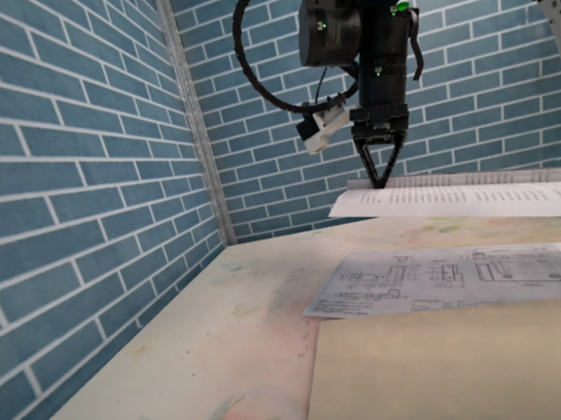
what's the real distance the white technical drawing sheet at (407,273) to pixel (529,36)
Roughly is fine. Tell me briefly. They're about 72 cm apart.
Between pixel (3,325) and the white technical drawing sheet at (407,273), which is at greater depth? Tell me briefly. Farther: the white technical drawing sheet at (407,273)
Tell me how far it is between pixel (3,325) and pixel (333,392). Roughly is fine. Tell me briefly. It comes to 32 cm.
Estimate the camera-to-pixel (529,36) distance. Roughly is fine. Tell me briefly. The depth is 67 cm.
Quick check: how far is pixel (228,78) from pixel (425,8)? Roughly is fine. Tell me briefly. roughly 51 cm
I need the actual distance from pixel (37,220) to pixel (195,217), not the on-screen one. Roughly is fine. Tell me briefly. I get 38 cm.
